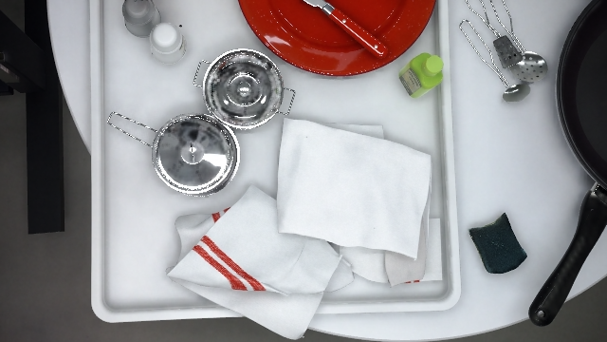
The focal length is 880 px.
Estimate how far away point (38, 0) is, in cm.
171.0
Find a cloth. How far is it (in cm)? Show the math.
Position in the image: (233, 257)
Opposite edges: (191, 213), (314, 314)
Apparent span = √((314 - 191)² + (314 - 213)²) = 159 px
True span ≈ 19.3 cm
Distance from the camera = focal length · true span / apparent span = 880 · 19.3 / 159 = 106.8 cm
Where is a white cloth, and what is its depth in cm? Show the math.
Position in the image: (319, 186)
Opposite edges: (277, 197), (429, 210)
Apparent span = √((429 - 277)² + (210 - 197)²) = 153 px
True span ≈ 19.2 cm
Distance from the camera = focal length · true span / apparent span = 880 · 19.2 / 153 = 110.4 cm
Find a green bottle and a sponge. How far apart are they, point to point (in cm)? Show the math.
Green bottle: pixel (431, 76), depth ≈ 102.7 cm
Sponge: pixel (498, 243), depth ≈ 110.3 cm
Difference in the image plane ≈ 22.3 cm
Depth difference = 110.3 - 102.7 = 7.6 cm
Distance = √(difference in the image plane² + depth difference²) = √(22.3² + 7.6²) = 23.6 cm
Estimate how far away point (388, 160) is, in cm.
108.0
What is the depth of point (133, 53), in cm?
109.3
